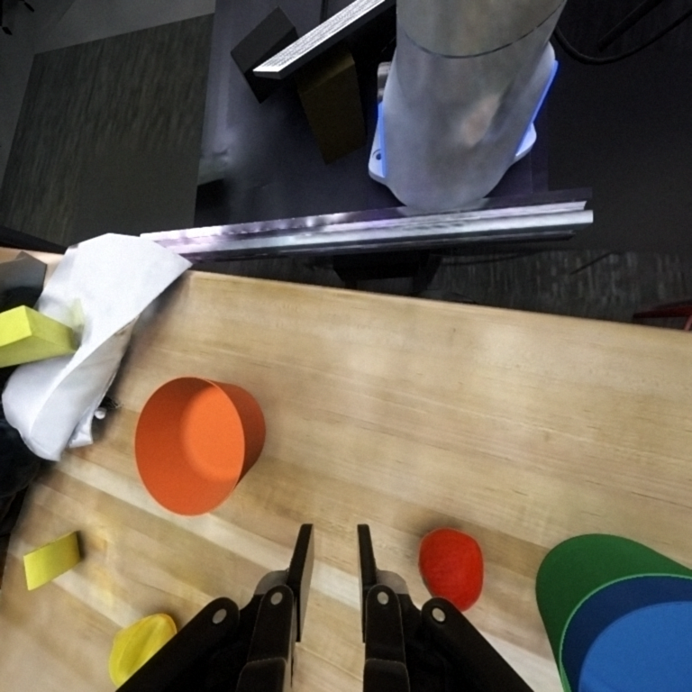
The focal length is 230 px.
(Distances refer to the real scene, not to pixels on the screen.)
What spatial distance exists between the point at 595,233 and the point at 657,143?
438mm

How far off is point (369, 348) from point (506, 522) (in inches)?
7.04

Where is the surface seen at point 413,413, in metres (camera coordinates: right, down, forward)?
(0.060, 0.060, 0.209)

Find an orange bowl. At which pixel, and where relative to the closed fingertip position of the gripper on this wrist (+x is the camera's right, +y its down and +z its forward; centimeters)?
(196, 417), offset (-15.9, -3.0, 12.7)

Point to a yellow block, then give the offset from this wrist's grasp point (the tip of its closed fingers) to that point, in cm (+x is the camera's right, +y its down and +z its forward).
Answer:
(26,334), offset (-32.9, -12.1, 11.4)

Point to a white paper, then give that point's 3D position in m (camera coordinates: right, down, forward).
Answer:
(115,287), at (-0.287, -0.073, 0.289)

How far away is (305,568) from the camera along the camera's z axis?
0.343 feet

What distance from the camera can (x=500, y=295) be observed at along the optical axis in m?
1.09

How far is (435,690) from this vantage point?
73 mm

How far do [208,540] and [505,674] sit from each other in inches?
11.37

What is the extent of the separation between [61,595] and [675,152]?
2.17 m

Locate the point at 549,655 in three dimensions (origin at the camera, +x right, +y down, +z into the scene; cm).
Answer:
(15.2, 23.1, 17.3)

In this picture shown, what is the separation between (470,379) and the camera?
200 mm

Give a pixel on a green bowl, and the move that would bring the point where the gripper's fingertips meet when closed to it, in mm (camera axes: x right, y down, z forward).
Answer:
(559, 588), offset (144, 48, 21)

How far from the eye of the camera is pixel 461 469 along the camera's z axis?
0.20 metres

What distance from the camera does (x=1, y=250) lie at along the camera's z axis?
1.244 feet

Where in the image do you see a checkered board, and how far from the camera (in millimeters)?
(345, 29), 235 millimeters

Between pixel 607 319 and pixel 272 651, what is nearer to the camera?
pixel 272 651

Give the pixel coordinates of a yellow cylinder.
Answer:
(65, 550)

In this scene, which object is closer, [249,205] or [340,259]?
[249,205]

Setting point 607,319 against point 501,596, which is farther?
point 607,319

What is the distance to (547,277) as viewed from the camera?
104.7cm

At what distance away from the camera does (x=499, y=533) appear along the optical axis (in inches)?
7.34
